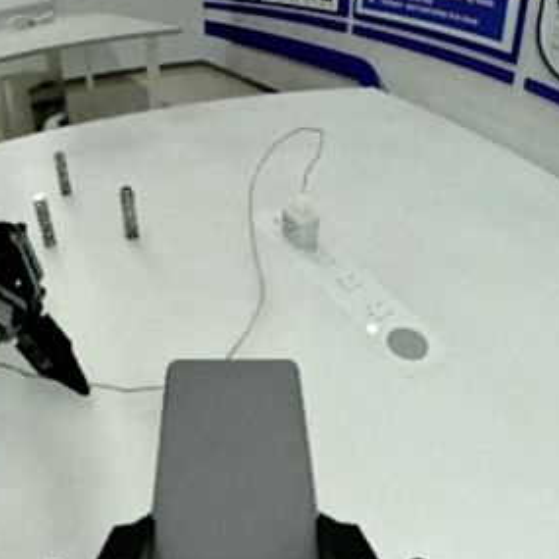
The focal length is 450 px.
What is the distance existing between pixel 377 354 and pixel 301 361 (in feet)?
0.209

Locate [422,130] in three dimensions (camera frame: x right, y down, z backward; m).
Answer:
(0.285, -0.289, -0.827)

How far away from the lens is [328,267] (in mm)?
440

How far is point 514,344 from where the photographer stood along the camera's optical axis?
14.72 inches

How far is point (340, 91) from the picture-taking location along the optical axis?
1.014 metres

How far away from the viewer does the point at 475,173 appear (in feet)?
2.227

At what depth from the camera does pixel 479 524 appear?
0.241 m

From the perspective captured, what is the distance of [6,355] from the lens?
1.034ft

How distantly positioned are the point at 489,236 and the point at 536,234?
0.087 m

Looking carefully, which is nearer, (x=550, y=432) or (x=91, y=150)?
(x=550, y=432)

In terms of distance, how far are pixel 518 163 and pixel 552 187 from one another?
9.1cm

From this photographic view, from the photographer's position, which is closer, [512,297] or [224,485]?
[224,485]

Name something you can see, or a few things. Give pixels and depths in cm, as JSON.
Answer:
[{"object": "small grey box", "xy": [236, 505], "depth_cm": 14.3}]

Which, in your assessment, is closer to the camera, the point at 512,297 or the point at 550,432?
the point at 550,432

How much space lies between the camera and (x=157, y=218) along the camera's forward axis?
0.494 meters

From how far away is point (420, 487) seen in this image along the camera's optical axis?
0.862 feet

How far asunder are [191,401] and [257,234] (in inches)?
12.59

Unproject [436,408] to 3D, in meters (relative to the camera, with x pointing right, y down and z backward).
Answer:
(0.118, 0.095, -0.314)
